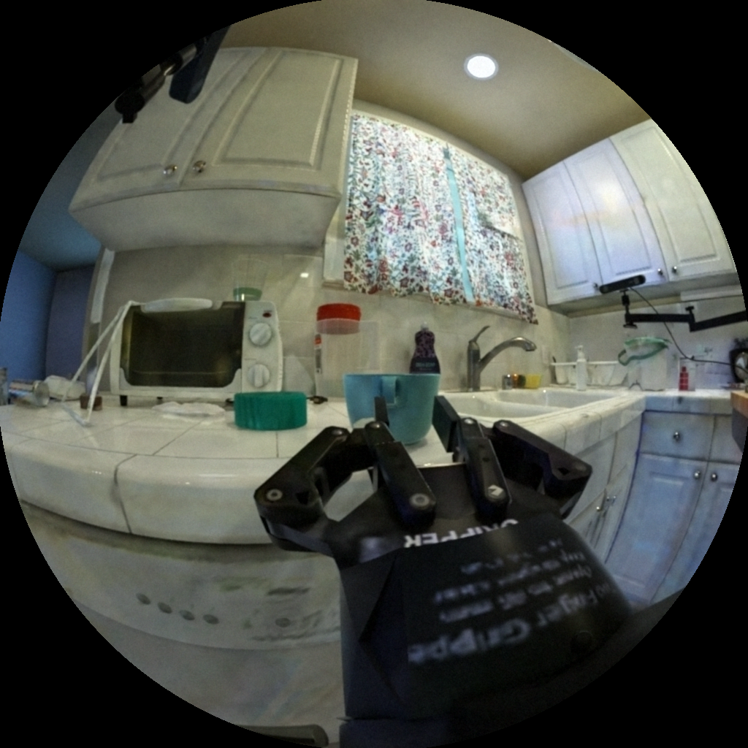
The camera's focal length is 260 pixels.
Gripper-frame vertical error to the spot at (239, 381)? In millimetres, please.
66 mm down
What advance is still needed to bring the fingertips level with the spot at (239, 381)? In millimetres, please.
247 mm
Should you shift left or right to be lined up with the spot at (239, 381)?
Left
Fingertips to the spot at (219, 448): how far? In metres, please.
0.170 m
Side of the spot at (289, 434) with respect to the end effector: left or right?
Left
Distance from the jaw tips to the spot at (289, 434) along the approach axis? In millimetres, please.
83 mm
